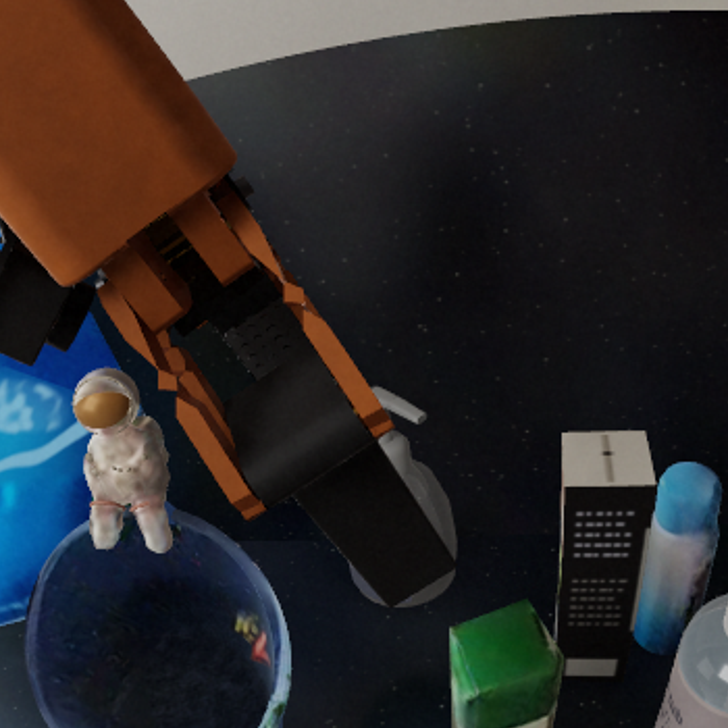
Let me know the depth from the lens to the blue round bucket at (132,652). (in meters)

0.420 metres.

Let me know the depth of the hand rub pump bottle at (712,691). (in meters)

0.258 metres.

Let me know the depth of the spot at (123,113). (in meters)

0.103 metres.

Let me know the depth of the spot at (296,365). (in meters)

0.139 metres.

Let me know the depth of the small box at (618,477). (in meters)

0.334 metres.

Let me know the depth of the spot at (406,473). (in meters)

0.460 metres.

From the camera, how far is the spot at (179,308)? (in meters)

0.123 metres.

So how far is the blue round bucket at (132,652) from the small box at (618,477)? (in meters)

0.323 metres.

